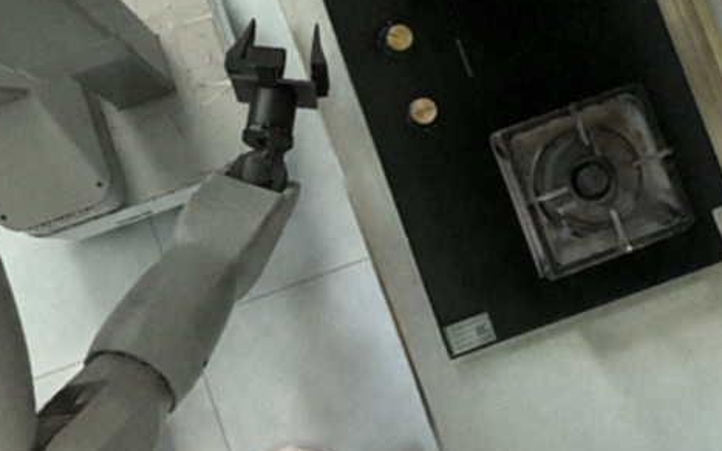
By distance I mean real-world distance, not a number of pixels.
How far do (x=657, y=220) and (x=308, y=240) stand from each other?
966mm

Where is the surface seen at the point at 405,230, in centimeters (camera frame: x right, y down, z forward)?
(6.4, 0.7, 128.9)

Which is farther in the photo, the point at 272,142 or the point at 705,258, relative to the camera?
the point at 705,258

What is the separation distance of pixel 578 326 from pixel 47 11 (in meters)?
0.81

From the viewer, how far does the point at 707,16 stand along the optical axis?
1.25 metres

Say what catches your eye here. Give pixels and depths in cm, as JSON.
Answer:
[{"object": "gas stove", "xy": [681, 196], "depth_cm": 121.8}]

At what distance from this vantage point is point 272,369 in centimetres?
206.8

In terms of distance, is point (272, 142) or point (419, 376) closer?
point (272, 142)

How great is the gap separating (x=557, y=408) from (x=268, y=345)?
3.030 feet

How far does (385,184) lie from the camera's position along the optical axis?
4.275 feet

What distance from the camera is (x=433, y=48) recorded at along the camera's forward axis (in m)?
1.30

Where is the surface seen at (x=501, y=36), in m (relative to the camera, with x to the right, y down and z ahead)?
(0.200, -0.268, 1.299)

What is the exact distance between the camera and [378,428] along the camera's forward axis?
2052mm

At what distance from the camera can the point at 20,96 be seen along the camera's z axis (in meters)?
1.64

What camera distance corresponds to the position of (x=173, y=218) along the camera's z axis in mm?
2095

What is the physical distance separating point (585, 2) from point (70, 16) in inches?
27.52

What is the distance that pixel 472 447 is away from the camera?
50.34 inches
